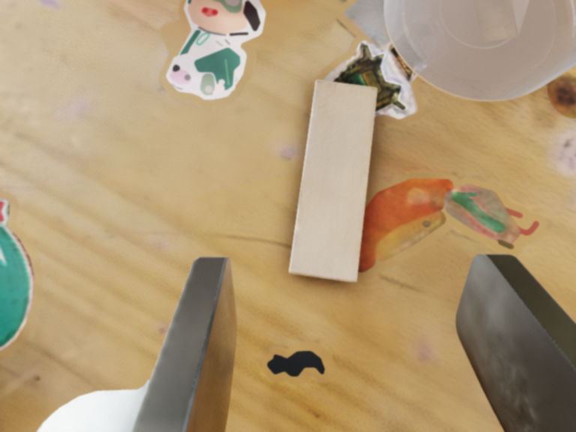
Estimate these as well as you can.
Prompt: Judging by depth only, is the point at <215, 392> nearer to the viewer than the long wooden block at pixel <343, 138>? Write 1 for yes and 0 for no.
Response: 1

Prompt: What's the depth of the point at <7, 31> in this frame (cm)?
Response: 16.2 centimeters

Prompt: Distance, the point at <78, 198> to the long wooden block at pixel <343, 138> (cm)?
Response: 10.9 centimeters

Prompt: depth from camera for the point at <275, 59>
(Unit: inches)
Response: 6.3 inches

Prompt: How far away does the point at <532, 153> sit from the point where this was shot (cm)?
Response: 15.3 centimeters

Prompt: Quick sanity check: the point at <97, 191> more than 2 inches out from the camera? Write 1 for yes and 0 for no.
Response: 1

